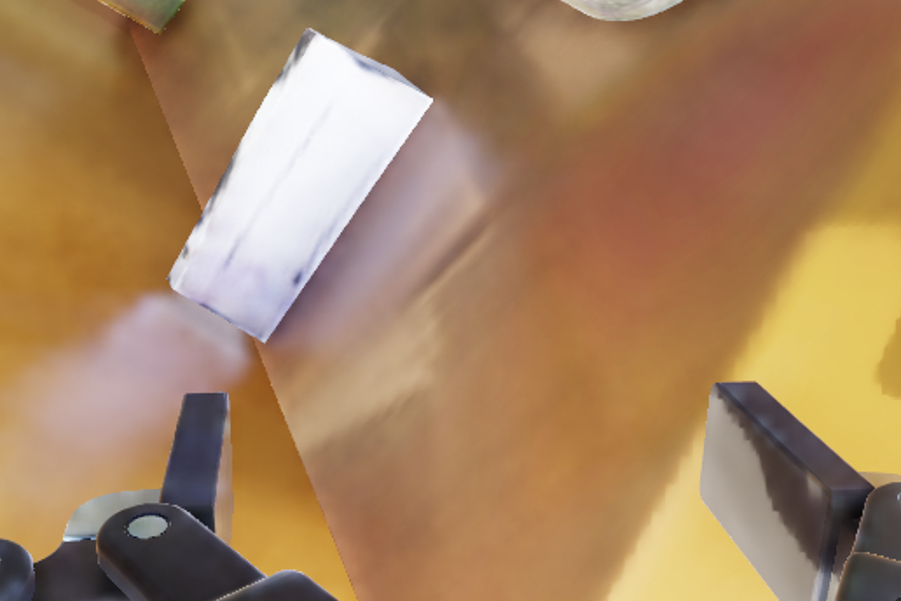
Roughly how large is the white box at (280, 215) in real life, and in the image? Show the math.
True size ~ 9.0 cm
Edges: (220, 317), (372, 59)
Size in the image = sqrt((372 - 220)**2 + (317 - 59)**2) = 299 px
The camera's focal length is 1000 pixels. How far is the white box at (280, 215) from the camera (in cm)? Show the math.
Distance from the camera = focal length * true size / size in the image = 1000 * 9.0 / 299 = 30.1 cm
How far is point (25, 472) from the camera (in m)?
0.21
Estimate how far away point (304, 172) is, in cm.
29.5
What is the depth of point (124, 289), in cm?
29.3
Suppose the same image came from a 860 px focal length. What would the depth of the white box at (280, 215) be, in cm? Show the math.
Distance from the camera = focal length * true size / size in the image = 860 * 9.0 / 299 = 25.9 cm
